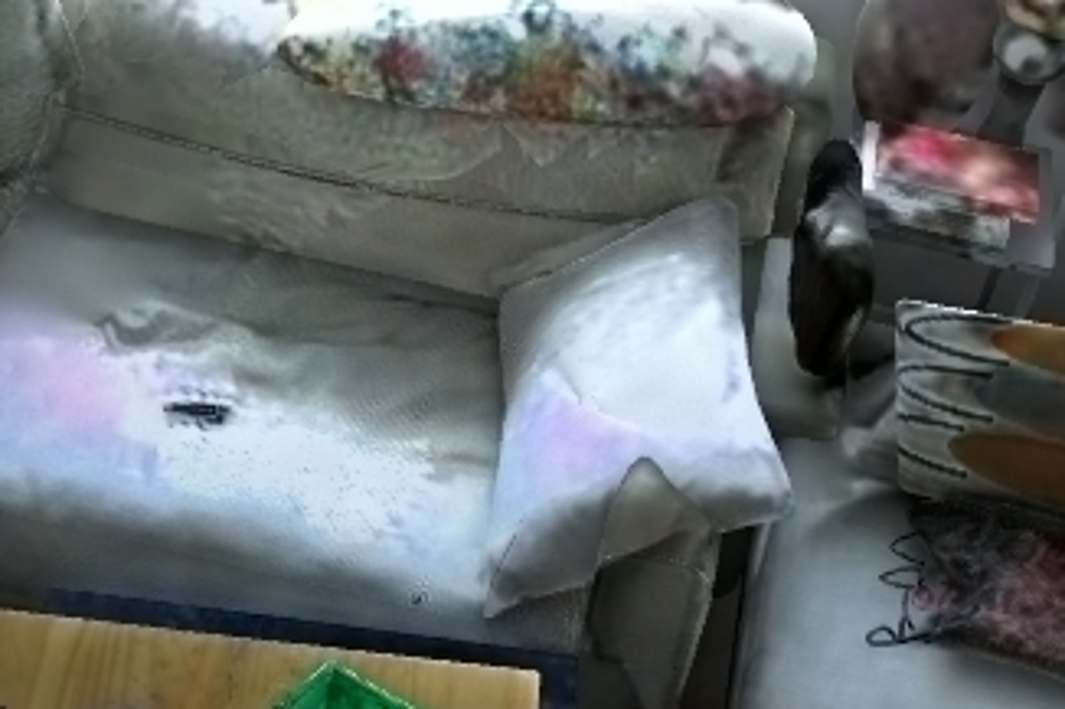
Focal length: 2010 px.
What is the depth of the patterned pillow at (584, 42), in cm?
260.0
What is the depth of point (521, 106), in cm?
259.9
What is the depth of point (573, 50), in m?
2.582
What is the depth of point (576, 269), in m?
2.618
